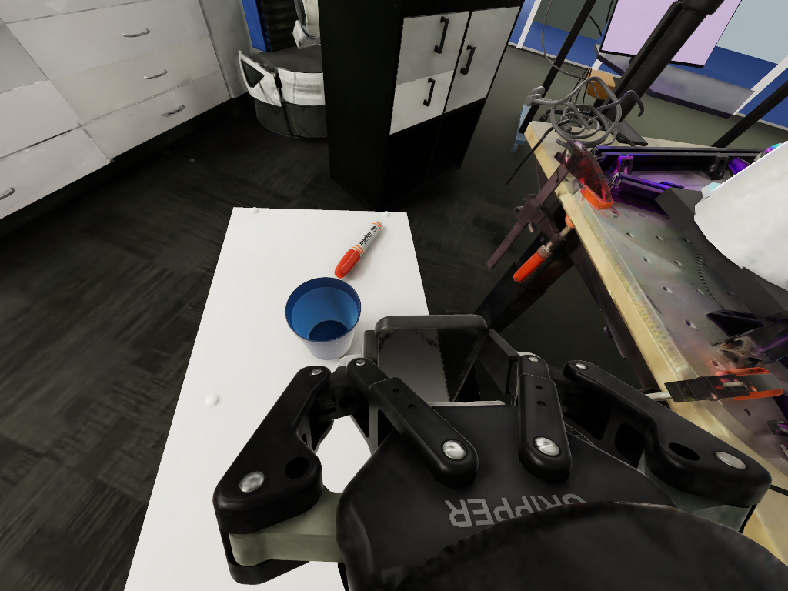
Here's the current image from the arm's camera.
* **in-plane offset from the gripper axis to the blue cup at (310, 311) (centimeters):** left 11.3 / down 3.1
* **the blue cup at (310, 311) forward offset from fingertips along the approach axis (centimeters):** 14.9
